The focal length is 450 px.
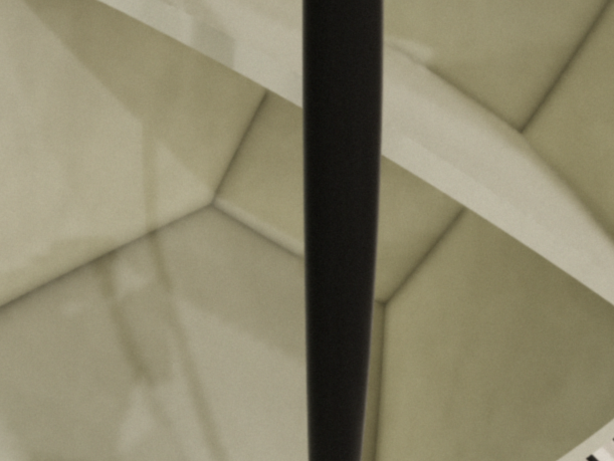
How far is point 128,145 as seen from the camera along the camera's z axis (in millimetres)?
286

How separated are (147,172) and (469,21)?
0.30 meters

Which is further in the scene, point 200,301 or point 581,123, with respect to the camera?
point 200,301

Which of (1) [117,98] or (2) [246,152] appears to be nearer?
(1) [117,98]

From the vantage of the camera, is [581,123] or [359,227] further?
[581,123]

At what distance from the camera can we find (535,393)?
0.21 m

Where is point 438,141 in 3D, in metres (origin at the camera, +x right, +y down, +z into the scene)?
(0.042, -0.028, 0.135)

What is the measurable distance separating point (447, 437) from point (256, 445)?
0.13 metres

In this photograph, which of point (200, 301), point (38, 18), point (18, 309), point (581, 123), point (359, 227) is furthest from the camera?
point (200, 301)

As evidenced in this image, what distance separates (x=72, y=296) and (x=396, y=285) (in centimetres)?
33.5

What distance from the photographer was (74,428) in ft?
0.75

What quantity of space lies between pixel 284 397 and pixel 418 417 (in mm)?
105

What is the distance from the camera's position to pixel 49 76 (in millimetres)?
185

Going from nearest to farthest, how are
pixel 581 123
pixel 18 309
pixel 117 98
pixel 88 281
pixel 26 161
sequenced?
pixel 26 161 < pixel 117 98 < pixel 18 309 < pixel 581 123 < pixel 88 281

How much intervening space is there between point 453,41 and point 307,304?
0.37 meters

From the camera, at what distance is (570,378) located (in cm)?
18.7

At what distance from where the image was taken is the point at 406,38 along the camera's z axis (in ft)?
1.21

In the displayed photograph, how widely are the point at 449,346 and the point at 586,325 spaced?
13.7 cm

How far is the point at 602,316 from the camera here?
7.38 inches

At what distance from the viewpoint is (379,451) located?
0.33 metres

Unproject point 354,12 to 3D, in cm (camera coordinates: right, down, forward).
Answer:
(0.6, -2.5, 4.8)

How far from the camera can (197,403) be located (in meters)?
0.29

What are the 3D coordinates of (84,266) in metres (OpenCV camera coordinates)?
(-0.180, 0.031, 0.329)
